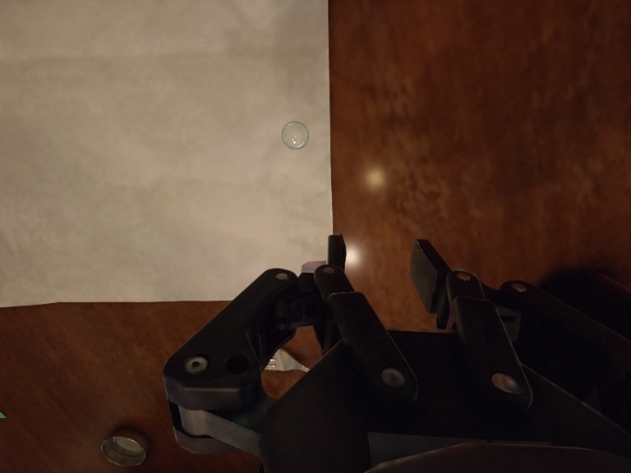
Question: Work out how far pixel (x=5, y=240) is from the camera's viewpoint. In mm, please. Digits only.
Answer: 244

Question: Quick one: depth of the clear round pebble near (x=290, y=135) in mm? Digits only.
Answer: 203

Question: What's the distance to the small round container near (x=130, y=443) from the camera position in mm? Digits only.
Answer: 325

